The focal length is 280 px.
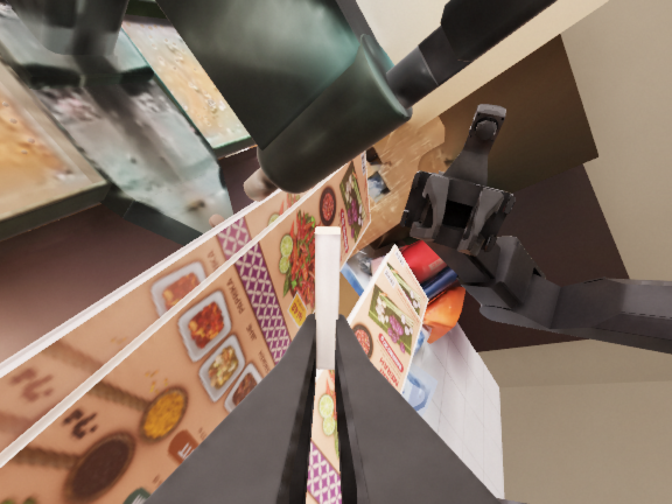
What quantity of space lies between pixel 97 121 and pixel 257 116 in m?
0.133

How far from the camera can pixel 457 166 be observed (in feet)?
0.977

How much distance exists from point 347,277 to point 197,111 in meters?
1.164

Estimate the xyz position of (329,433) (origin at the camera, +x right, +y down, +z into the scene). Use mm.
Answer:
(-6, 176, 273)

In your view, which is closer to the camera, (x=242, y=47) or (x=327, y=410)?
(x=242, y=47)

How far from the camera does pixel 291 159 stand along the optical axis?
0.145 meters

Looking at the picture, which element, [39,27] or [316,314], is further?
[39,27]

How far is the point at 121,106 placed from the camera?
0.209 meters

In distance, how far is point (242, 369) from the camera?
0.217 metres

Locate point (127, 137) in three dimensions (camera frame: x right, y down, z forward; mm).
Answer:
(-149, -83, 203)

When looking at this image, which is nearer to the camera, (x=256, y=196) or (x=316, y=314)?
(x=316, y=314)

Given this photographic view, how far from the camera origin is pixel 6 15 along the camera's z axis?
168mm

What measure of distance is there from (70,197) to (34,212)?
18mm

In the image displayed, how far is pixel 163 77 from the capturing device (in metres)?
0.256

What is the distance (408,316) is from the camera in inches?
18.23

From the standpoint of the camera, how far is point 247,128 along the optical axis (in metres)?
0.149

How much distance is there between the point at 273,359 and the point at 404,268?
323 mm
